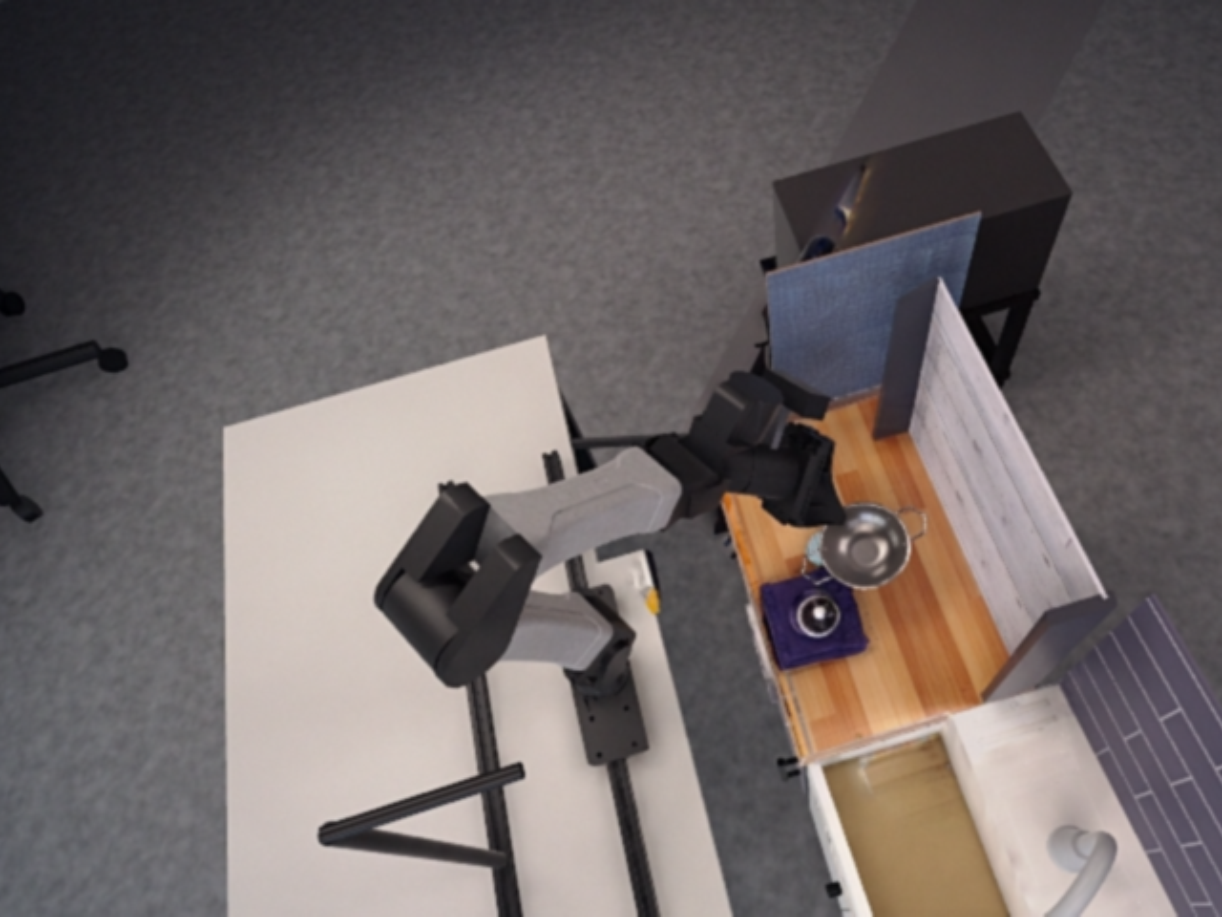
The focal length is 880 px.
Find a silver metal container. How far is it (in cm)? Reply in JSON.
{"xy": [865, 547], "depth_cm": 99.4}
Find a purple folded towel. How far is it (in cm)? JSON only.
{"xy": [789, 644], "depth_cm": 99.8}
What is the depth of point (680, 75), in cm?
222.8
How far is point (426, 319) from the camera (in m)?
1.96
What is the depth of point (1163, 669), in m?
0.71
